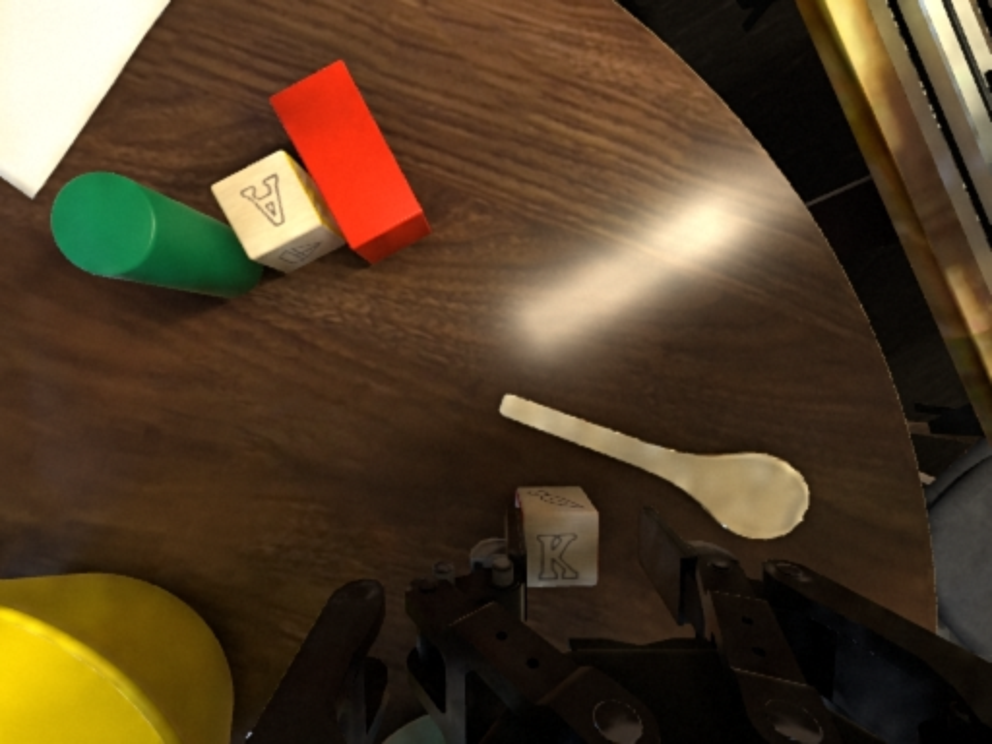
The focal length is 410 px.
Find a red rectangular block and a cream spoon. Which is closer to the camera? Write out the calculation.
Red rectangular block: at (307, 115), depth ≈ 14.5 cm
Cream spoon: at (744, 508), depth ≈ 18.8 cm
Depths: 14.5 < 18.8
Closer to the camera: red rectangular block
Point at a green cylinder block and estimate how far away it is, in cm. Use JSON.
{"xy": [140, 241], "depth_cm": 11.7}
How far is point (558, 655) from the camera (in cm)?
7.8
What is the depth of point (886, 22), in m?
0.389
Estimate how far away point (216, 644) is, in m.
0.178
